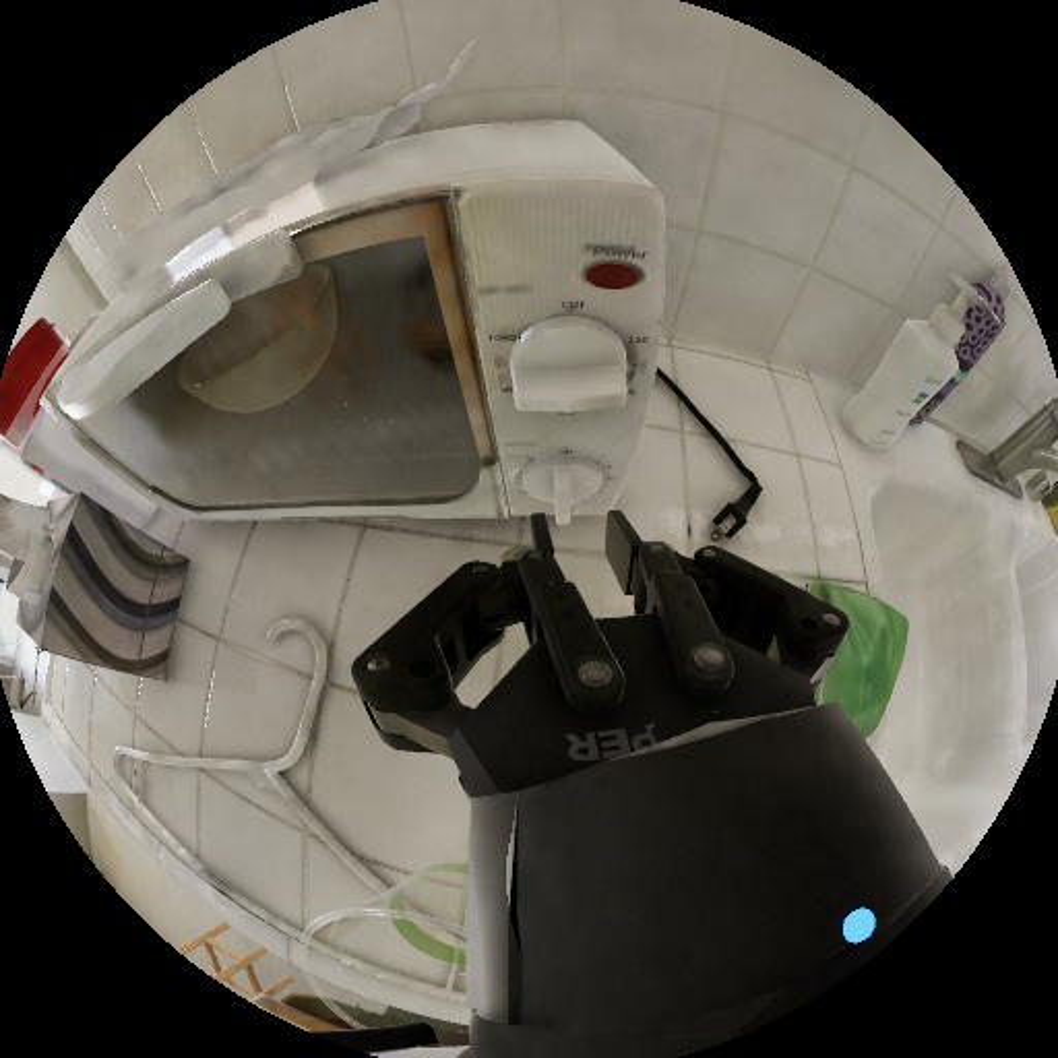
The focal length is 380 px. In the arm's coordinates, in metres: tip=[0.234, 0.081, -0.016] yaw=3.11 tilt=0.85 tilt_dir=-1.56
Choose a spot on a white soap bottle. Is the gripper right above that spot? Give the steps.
White soap bottle: at (889, 397)
Going straight down, the gripper lands at: (566, 576)
Error right in the picture ≈ 0.309 m
Error up in the picture ≈ 0.111 m
Picture right, in the arm's axes = (cos(yaw), sin(yaw)) = (cos(3.11), sin(3.11)) = (-1.000, 0.032)
Picture up, in the arm's axes = (-sin(yaw), cos(yaw)) = (-0.032, -1.000)
Move = error right × picture right + error up × picture up = 0.309 × (-1.000, 0.032) + 0.111 × (-0.032, -1.000) = (-0.313, -0.101) m
New position = tip + move = (0.234, 0.081) + (-0.313, -0.101) = (-0.079, -0.020) m
Length of the move = √((-0.313)² + (-0.101)²) = 0.329 m
Lined up (within 0.02 m)? 0.329 ≥ 0.02, so no
